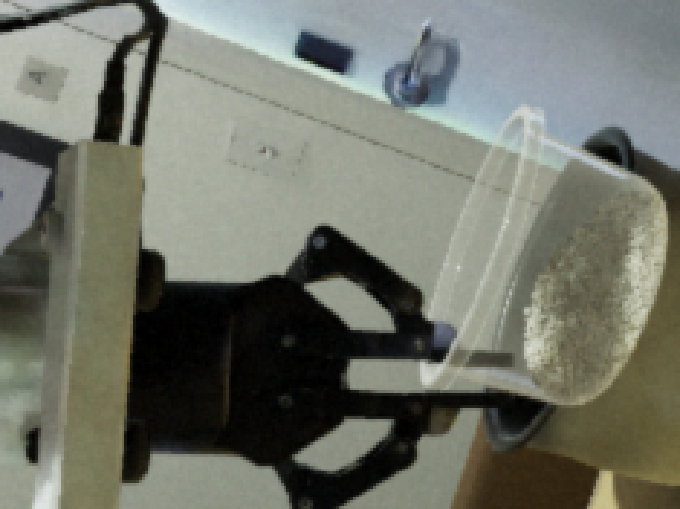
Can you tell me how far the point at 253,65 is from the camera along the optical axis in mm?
1636

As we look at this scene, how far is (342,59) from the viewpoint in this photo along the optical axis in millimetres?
1783

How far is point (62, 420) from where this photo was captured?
0.35m

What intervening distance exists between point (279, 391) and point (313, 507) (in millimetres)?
52

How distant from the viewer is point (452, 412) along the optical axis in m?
0.46

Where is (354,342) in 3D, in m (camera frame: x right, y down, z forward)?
(0.007, 0.039, 0.453)

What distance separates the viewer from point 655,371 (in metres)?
0.61

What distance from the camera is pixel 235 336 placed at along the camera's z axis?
1.477 feet

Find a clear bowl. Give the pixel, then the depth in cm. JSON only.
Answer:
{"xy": [554, 273], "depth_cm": 41.8}

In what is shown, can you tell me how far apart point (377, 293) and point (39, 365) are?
0.15 m

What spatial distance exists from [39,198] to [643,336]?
3.883ft

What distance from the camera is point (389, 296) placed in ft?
1.50

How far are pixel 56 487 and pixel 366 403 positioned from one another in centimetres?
14.0

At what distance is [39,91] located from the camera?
161.6 cm

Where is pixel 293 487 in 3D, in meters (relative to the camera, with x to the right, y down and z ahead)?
(-0.019, 0.100, 0.444)
